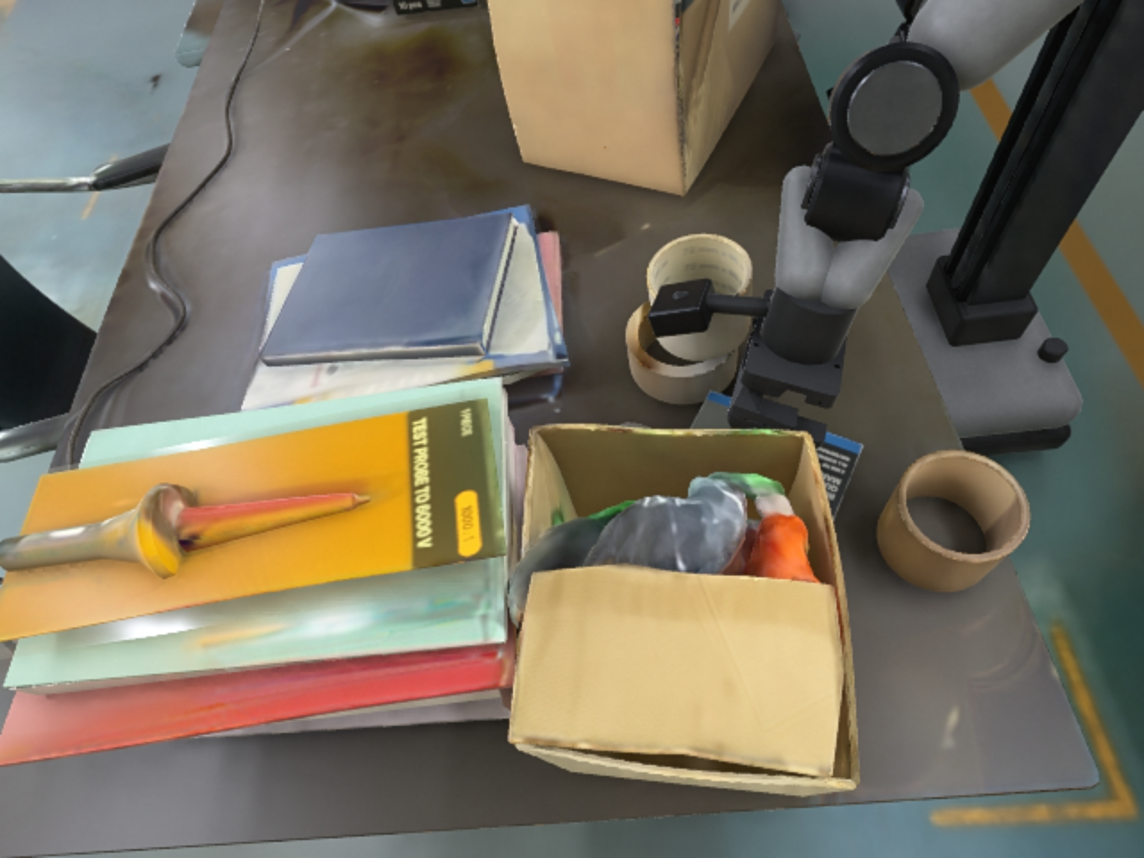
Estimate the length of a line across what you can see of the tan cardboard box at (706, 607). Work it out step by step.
Physical size ≈ 18.1 cm
Edge pixels: (527, 595), (848, 617)
Apparent size = √((848 − 527)² + (617 − 595)²) = 322 px
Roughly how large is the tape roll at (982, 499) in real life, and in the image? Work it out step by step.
Physical size ≈ 11.1 cm
Edge pixels: (895, 573), (1002, 466)
Apparent size = √((1002 − 895)² + (573 − 466)²) = 151 px
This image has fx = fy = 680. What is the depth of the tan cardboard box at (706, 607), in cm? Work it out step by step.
Depth = focal length × physical size ÷ apparent size = 680 × 18.1 ÷ 322 = 38.2 cm
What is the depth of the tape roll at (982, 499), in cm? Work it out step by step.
Depth = focal length × physical size ÷ apparent size = 680 × 11.1 ÷ 151 = 50.0 cm
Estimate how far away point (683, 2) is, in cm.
60.4
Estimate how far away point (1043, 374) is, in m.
1.221
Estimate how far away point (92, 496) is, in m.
0.461
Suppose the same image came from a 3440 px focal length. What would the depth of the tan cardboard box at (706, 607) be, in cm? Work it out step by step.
Depth = focal length × physical size ÷ apparent size = 3440 × 18.1 ÷ 322 = 193.4 cm
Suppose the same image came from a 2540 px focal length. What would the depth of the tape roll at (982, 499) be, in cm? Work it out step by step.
Depth = focal length × physical size ÷ apparent size = 2540 × 11.1 ÷ 151 = 186.7 cm
